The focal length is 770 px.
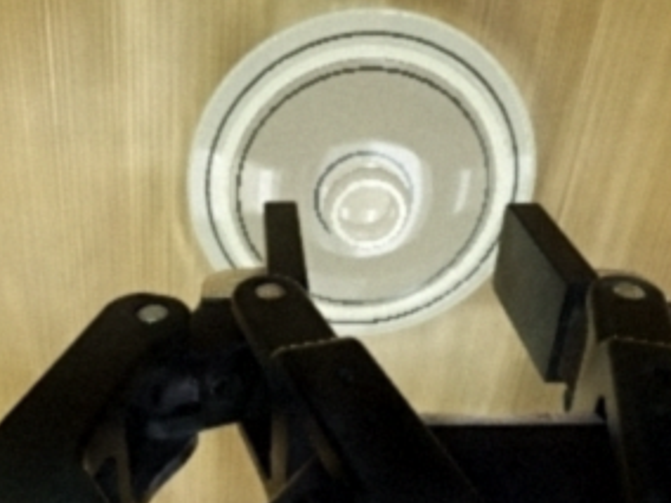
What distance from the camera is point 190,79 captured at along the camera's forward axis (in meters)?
0.20

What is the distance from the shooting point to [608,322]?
121 millimetres

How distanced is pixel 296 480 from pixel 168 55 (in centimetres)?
13.5

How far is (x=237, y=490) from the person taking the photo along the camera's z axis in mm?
266

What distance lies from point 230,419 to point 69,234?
11.1 cm

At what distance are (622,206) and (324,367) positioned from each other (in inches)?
6.18

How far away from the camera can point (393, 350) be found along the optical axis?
24.4 cm

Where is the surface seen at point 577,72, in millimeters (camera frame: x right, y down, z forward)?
(62, -46, 209)

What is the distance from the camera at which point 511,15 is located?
20.0cm

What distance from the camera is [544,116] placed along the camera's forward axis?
21.4 centimetres

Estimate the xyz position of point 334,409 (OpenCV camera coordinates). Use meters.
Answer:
(0.000, 0.019, 0.090)

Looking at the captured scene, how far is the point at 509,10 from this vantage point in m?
0.20

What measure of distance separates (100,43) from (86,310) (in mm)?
79

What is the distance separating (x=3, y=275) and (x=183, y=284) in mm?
52

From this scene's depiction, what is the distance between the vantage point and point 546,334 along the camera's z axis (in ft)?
0.48

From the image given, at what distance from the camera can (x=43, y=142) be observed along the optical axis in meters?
0.20

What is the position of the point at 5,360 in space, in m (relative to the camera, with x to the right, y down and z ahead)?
(-0.103, 0.034, 0.232)
